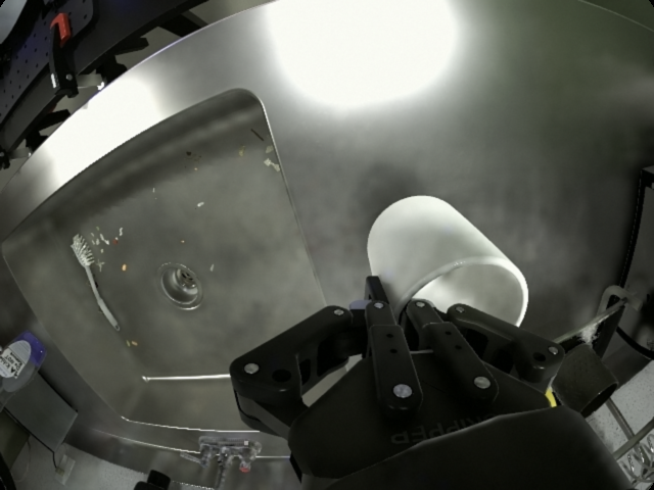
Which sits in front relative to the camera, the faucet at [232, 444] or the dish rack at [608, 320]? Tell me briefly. The dish rack.
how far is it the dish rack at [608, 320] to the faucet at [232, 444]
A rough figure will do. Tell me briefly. Somewhere around 76 centimetres.
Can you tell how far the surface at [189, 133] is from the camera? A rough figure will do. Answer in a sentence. That's 37 centimetres.
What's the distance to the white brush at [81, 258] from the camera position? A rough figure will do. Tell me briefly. About 45 centimetres from the camera.
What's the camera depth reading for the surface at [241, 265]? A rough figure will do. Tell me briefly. 49 centimetres, roughly.
